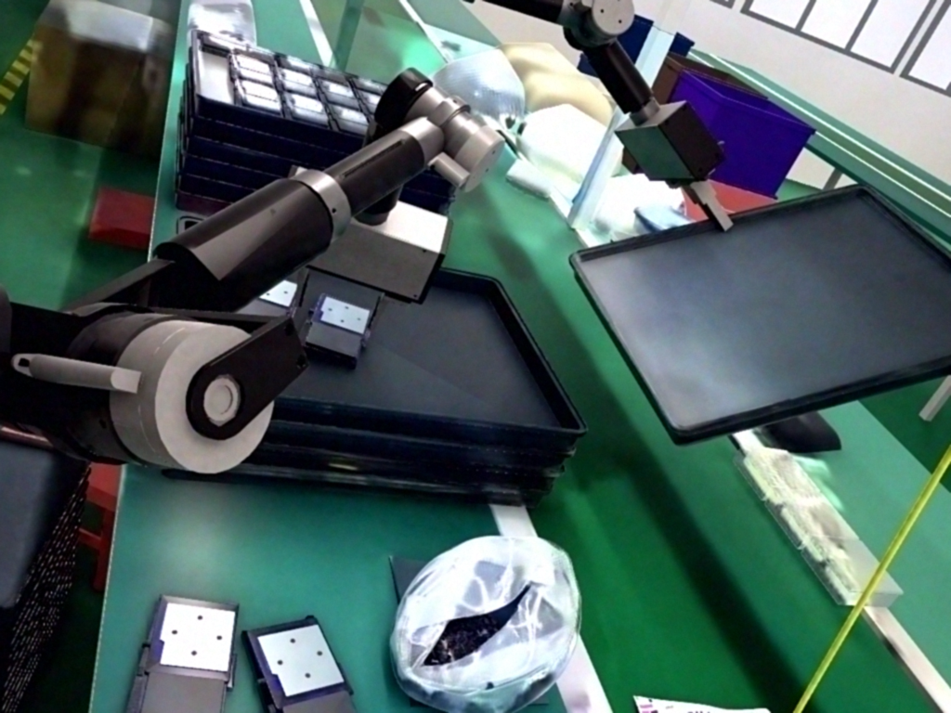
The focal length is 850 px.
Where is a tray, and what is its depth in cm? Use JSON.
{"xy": [225, 134], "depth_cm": 118.3}
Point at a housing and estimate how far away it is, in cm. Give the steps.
Position in the image: (288, 670)
Opposite edges: (256, 685), (335, 660)
Apparent size = √((335 - 256)² + (685 - 660)²) = 83 px
Actual size ≈ 6.4 cm
Distance from the camera = focal length · actual size / apparent size = 850 · 6.4 / 83 = 65.5 cm
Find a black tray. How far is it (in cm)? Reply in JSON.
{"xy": [776, 323], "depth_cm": 94.0}
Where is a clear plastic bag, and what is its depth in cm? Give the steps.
Position in the image: (539, 593)
Opposite edges: (391, 624), (580, 624)
Apparent size = 580 - 391 = 189 px
Actual size ≈ 15.2 cm
Distance from the camera = focal length · actual size / apparent size = 850 · 15.2 / 189 = 68.4 cm
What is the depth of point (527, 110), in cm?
260.2
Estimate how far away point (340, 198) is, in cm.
53.0
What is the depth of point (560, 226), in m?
1.808
